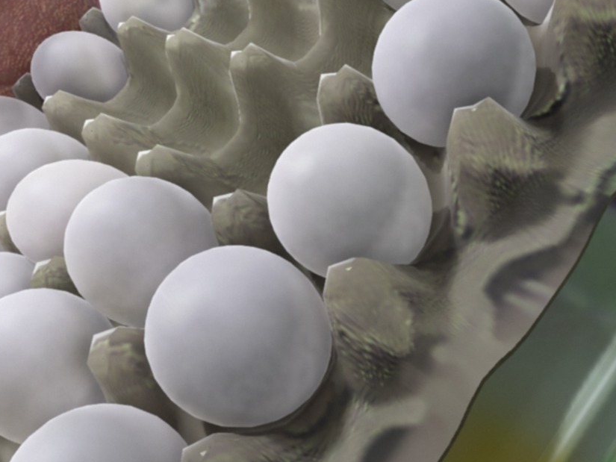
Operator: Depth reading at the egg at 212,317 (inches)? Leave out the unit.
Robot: 4.7
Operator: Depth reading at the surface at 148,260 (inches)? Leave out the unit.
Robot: 6.0
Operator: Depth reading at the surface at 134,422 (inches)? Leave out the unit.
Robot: 5.1
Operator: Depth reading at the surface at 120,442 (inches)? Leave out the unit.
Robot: 4.8
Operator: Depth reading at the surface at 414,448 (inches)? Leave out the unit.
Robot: 4.8
